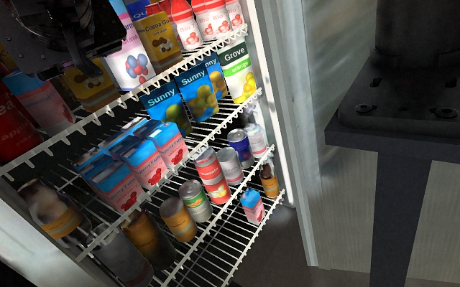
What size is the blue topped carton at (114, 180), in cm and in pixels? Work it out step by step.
True size: about 7.2 cm
Opposite edges: (104, 167), (133, 204)
Size in pixels = sqrt((133 - 104)^2 + (204 - 167)^2) = 47 px
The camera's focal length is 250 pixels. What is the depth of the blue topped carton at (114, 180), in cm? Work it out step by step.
Distance = focal length * true size / size in pixels = 250 * 7.2 / 47 = 38.3 cm
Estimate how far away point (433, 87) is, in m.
0.15
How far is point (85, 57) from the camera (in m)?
0.22
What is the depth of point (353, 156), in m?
0.68
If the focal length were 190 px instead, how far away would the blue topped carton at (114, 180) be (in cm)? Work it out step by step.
Distance = focal length * true size / size in pixels = 190 * 7.2 / 47 = 29.1 cm
